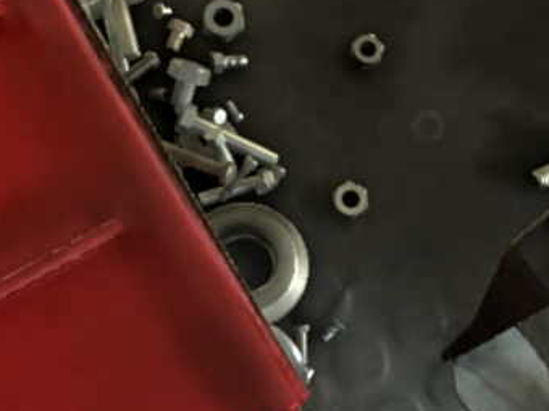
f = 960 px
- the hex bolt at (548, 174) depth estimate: 0.404 m
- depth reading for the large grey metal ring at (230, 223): 0.370 m
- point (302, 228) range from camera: 0.394 m
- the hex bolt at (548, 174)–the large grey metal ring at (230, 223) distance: 0.139 m
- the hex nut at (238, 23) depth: 0.407 m
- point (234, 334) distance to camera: 0.249 m
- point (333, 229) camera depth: 0.395 m
